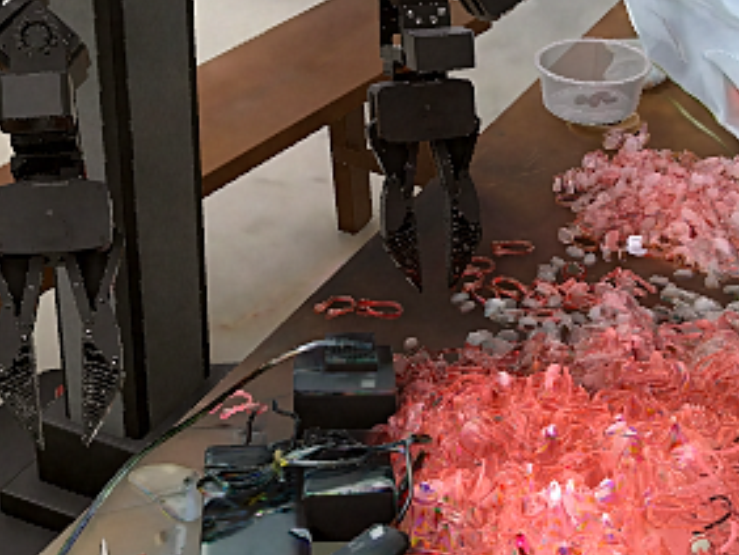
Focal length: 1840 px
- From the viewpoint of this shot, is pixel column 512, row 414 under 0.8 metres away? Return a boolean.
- false
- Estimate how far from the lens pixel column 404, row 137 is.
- 1.47 metres
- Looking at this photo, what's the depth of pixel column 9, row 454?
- 2.05 metres
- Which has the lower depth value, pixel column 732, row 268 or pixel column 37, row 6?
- pixel column 37, row 6
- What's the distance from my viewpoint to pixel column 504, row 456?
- 1.30 metres
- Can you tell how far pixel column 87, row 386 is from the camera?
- 1.20 metres
